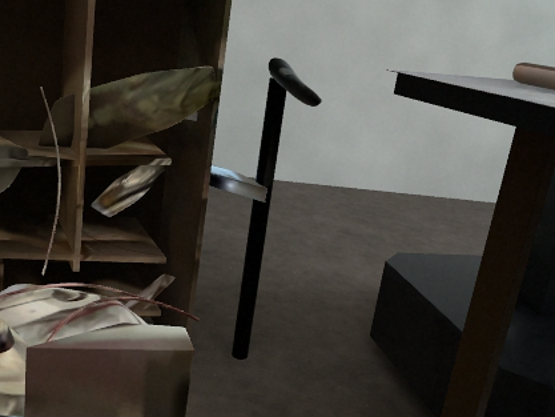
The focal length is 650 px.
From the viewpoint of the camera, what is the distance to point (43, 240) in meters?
1.281

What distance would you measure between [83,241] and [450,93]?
83.0 cm

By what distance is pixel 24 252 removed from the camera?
3.950 ft

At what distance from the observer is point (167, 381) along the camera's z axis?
49.5 cm

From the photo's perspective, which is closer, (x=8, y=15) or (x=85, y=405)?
(x=85, y=405)

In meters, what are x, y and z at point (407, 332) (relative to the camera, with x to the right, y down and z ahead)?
(0.295, 0.283, 1.503)

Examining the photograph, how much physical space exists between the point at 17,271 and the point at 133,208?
0.999 feet

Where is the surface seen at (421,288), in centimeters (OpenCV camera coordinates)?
(32.2, 18.0, 148.8)

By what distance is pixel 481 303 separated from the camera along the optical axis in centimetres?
96.6

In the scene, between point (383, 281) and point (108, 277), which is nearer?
point (108, 277)

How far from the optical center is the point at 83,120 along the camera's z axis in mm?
1174

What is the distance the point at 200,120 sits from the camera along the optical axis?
1346 millimetres

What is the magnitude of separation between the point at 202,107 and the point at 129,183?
22.1cm

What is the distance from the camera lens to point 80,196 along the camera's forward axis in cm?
121.6

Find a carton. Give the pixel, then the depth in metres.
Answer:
[124,369], 0.482 metres

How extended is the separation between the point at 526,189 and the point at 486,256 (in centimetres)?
11.1

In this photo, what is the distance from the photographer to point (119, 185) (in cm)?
126.5

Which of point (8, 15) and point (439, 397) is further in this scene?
point (439, 397)
